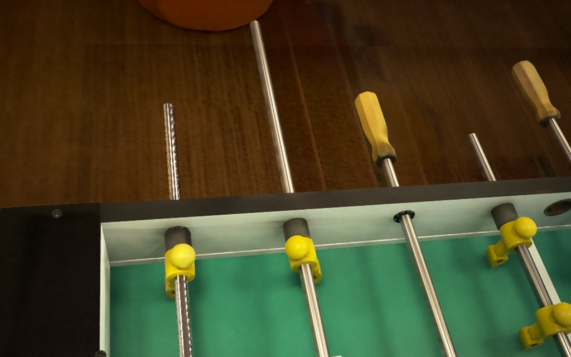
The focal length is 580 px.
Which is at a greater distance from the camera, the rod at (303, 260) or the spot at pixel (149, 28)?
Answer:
spot at pixel (149, 28)
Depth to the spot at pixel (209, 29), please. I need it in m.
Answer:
2.07
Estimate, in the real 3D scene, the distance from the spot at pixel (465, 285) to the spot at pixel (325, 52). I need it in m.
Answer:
1.47
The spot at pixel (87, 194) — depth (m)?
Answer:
1.64
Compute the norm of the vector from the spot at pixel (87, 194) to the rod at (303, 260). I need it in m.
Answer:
1.12
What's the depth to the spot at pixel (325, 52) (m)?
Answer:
2.13
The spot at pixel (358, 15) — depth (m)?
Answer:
2.29
